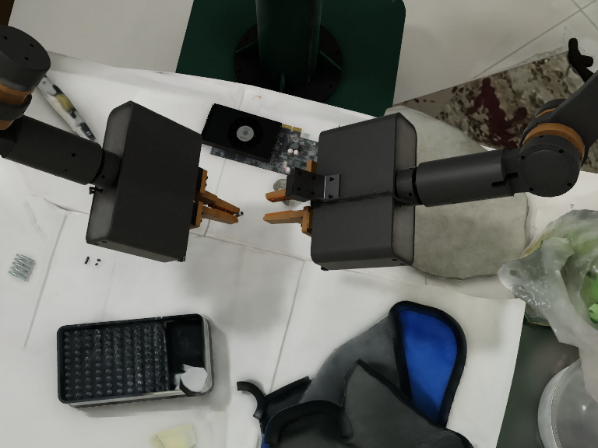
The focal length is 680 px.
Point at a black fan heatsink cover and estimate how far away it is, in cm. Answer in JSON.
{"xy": [225, 124], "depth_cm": 89.2}
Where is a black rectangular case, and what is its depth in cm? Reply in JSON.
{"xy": [84, 365], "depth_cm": 78.2}
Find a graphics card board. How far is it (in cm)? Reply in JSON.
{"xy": [278, 162], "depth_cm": 89.6}
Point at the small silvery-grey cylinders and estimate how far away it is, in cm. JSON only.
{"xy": [19, 264], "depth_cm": 84.5}
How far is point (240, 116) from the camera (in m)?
0.90
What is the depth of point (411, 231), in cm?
64.4
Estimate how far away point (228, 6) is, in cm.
161.1
